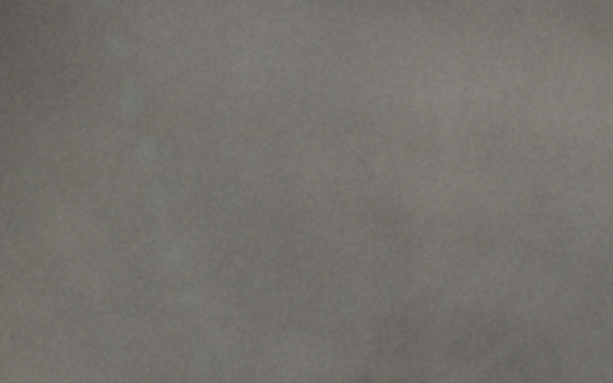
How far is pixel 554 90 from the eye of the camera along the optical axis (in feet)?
0.463

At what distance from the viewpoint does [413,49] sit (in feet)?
0.484

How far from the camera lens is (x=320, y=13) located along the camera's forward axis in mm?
152

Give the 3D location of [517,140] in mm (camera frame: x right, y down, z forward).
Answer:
(50, -12, 141)

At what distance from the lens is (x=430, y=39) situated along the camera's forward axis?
147 millimetres

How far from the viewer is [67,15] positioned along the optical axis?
0.161 m

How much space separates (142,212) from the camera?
6.02 inches

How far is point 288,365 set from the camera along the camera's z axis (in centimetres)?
14.4

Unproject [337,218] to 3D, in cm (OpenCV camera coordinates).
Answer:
(0.8, 0.6, 14.6)

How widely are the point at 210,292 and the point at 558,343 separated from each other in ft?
0.266

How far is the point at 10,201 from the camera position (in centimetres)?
15.8

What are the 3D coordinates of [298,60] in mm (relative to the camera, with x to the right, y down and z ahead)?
(-1, -31, 151)

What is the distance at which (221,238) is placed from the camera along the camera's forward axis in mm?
149
